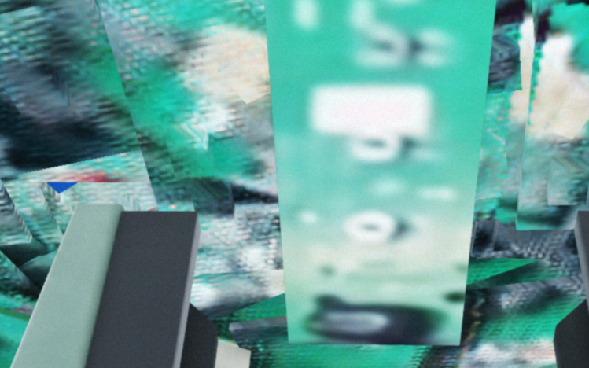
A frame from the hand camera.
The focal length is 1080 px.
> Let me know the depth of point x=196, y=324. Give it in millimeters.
118 mm
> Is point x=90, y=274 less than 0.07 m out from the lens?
no
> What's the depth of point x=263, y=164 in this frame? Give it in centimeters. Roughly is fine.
15 cm
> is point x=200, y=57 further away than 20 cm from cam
no
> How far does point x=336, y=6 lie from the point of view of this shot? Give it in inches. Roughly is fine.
5 in
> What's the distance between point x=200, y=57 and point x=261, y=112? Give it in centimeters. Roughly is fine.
1 cm
